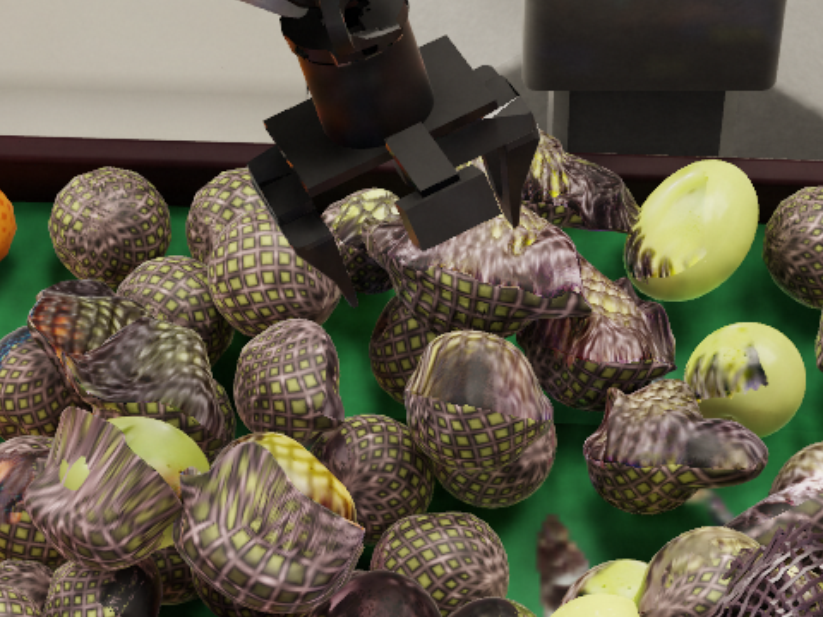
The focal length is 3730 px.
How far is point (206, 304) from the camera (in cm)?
210.7
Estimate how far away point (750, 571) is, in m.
1.914
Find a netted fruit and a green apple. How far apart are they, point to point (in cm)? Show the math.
Netted fruit: at (475, 427), depth ≈ 197.3 cm
Green apple: at (698, 206), depth ≈ 210.6 cm
Difference across the image ≈ 17.4 cm
Depth difference = 210.6 - 197.3 = 13.3 cm
Straight-line distance = √(difference across the image² + depth difference²) = √(17.4² + 13.3²) = 21.9 cm
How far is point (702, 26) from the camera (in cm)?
235.5
